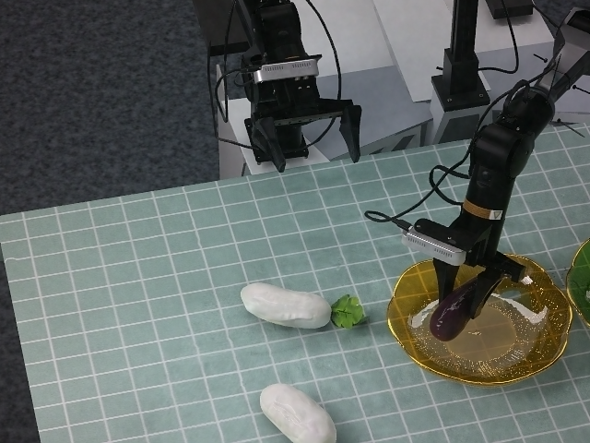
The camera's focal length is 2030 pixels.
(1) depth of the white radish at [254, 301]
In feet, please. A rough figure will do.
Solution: 9 feet
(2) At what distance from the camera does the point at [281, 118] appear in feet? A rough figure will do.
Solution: 9 feet
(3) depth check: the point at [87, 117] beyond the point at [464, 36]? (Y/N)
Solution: Y
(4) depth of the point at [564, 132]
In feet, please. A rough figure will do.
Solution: 10 feet
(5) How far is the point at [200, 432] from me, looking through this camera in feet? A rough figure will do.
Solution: 9 feet
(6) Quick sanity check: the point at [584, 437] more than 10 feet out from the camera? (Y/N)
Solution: N
